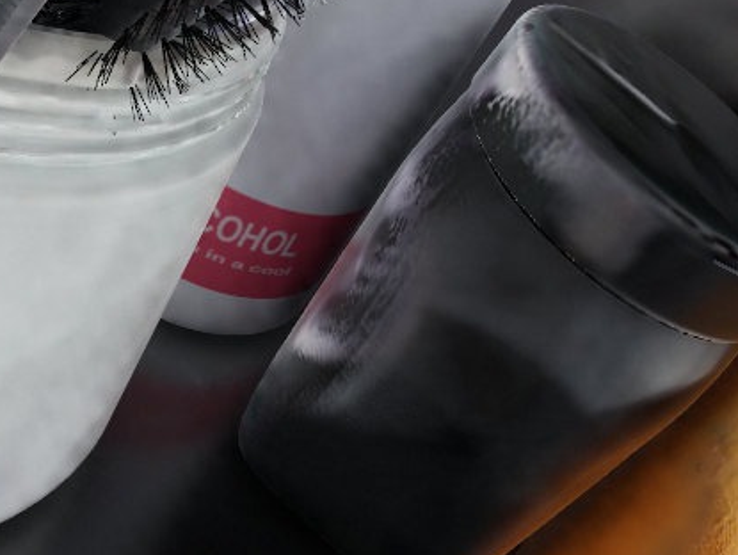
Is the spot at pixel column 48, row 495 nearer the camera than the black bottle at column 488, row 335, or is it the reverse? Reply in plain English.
Going with the black bottle at column 488, row 335.

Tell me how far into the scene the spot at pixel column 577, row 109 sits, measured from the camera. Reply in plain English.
Depth: 17.3 cm.

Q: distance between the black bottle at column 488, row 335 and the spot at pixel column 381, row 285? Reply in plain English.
Around 2.7 cm, point to point.

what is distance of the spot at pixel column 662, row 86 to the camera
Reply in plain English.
Roughly 21.2 cm from the viewpoint.

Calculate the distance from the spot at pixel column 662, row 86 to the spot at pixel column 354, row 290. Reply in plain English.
9.1 cm

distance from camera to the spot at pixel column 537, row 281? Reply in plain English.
I'd say 17.8 cm.

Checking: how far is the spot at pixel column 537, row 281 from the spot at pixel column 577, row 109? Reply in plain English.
~3.5 cm

